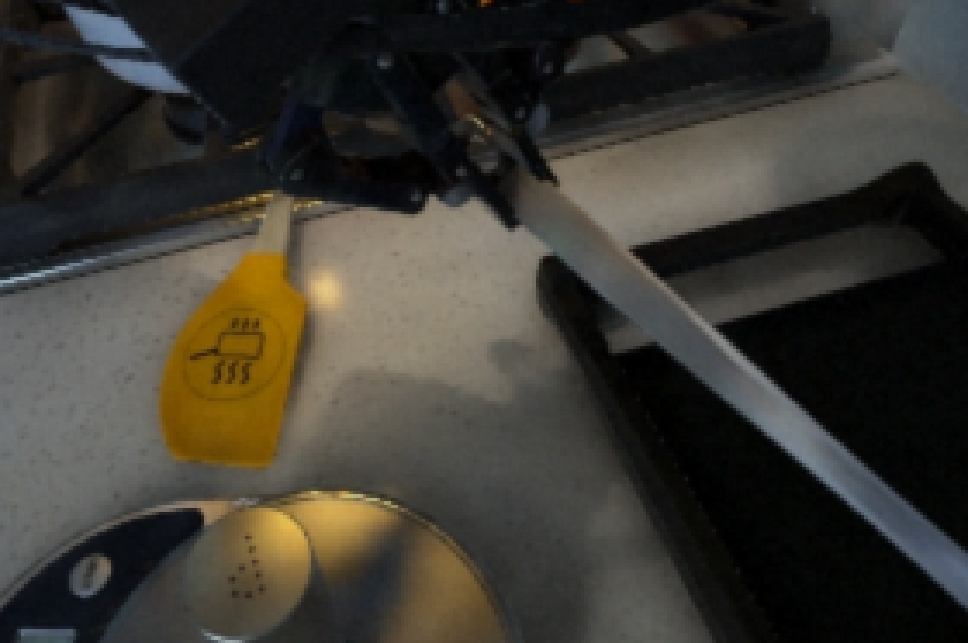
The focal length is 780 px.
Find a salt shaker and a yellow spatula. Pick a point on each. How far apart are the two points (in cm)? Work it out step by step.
Salt shaker: at (271, 630), depth ≈ 17.7 cm
Yellow spatula: at (198, 409), depth ≈ 35.6 cm
Difference in the image plane ≈ 7.0 cm
Depth difference = 35.6 − 17.7 = 17.9 cm
Straight-line distance = √(difference in the image plane² + depth difference²) = √(7.0² + 17.9²) = 19.2 cm
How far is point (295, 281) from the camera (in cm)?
41.8
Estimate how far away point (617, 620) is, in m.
0.29
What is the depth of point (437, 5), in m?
0.25
